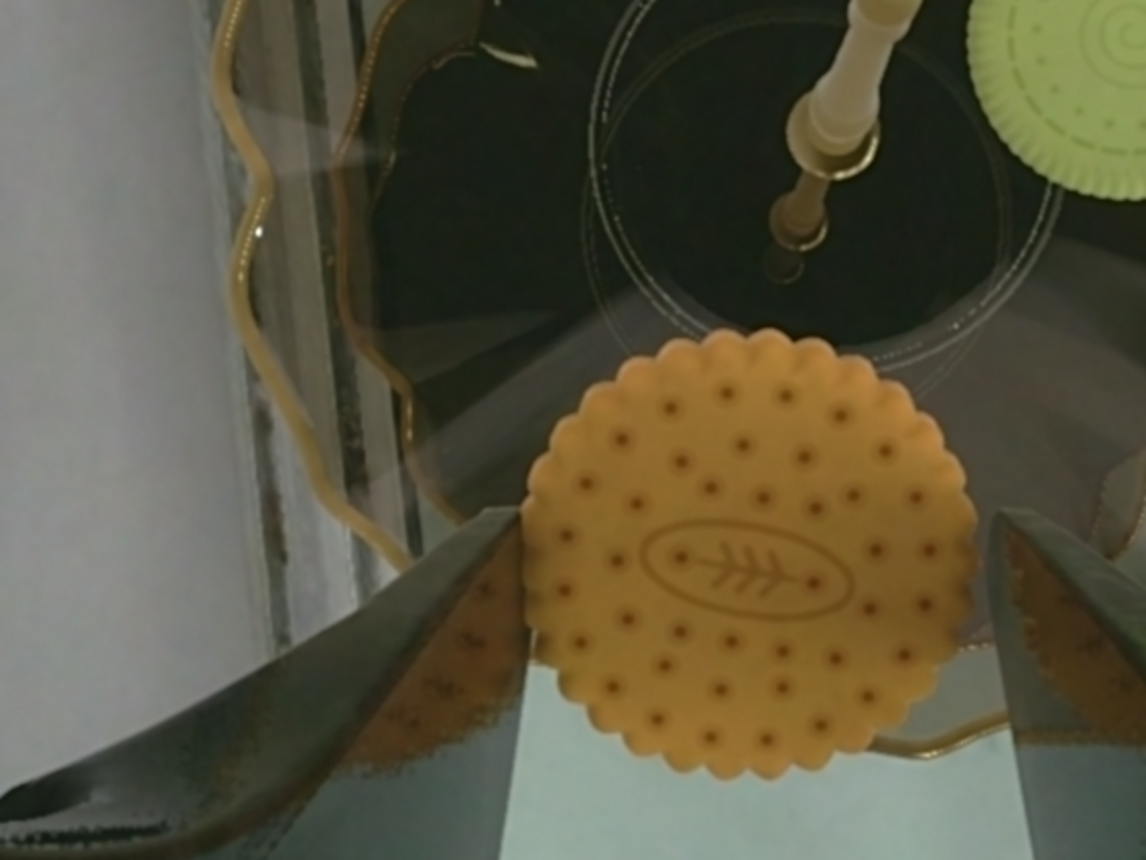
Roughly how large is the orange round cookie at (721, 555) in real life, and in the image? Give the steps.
Actual span ≈ 4.7 cm
Edges: (522, 561), (975, 548)
Span in pixels = √((975 − 522)² + (561 − 548)²) = 453 px
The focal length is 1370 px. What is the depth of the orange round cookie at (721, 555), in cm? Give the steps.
Depth = focal length × actual span ÷ span in pixels = 1370 × 4.7 ÷ 453 = 14.2 cm
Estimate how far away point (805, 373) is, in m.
0.14
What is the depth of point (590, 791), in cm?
43.7
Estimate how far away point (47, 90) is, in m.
0.38
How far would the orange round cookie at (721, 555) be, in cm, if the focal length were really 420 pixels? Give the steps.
Depth = focal length × actual span ÷ span in pixels = 420 × 4.7 ÷ 453 = 4.4 cm
